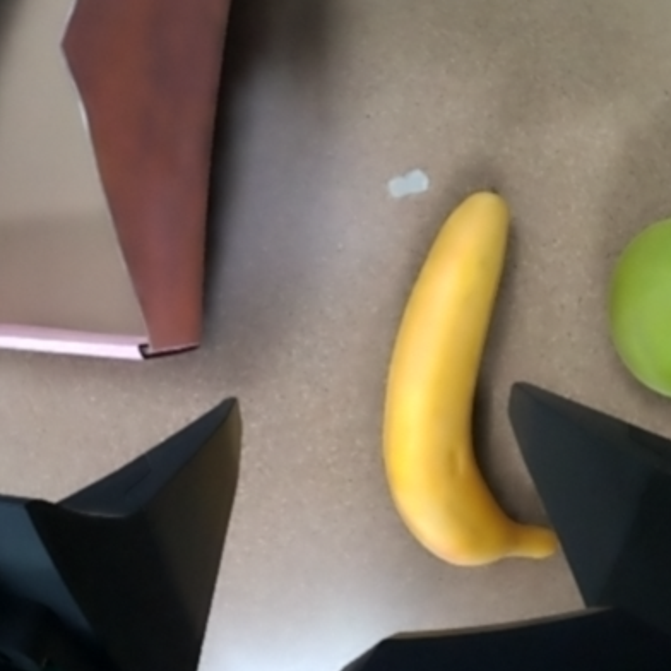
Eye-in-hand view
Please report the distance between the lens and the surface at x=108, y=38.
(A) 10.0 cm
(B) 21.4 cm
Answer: A
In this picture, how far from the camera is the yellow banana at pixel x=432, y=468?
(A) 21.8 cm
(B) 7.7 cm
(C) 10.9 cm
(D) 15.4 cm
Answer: D
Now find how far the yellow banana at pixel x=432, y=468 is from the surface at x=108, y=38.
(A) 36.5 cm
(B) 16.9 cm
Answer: B
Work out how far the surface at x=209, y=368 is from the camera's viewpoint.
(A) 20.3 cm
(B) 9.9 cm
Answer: A
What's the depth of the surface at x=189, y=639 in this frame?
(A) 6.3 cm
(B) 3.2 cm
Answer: A
